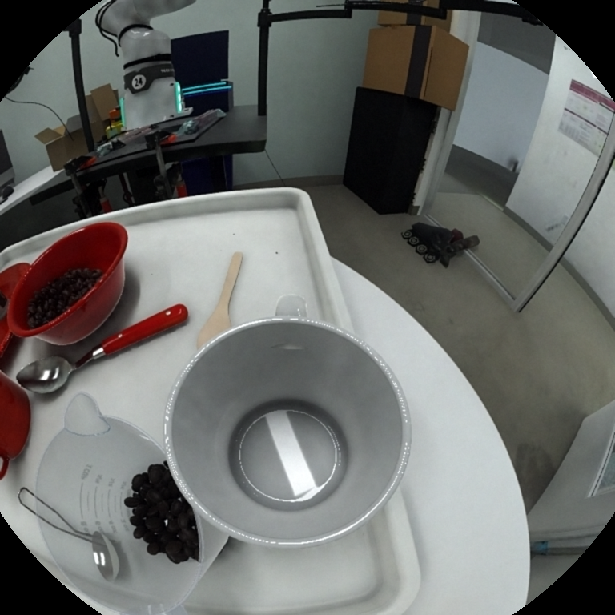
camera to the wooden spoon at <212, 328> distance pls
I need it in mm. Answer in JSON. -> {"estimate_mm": 201}
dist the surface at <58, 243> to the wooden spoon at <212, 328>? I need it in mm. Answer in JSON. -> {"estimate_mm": 241}
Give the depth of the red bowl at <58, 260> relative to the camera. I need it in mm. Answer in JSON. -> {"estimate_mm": 200}
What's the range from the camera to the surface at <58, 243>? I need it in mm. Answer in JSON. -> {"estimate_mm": 196}
